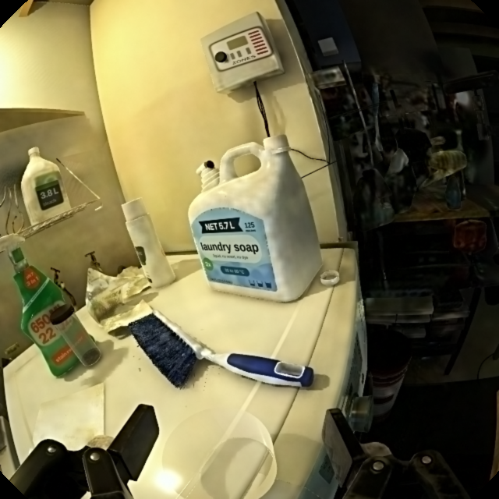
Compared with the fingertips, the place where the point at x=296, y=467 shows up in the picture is lower.
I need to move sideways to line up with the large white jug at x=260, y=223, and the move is 2.2 cm right.
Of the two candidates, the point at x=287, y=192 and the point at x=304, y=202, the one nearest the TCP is the point at x=287, y=192.
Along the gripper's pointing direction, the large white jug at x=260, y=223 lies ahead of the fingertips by 22.4 cm.
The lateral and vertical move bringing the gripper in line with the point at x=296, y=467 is 4.5 cm right and 9.7 cm down.
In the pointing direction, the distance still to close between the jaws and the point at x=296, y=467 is 2.4 cm.
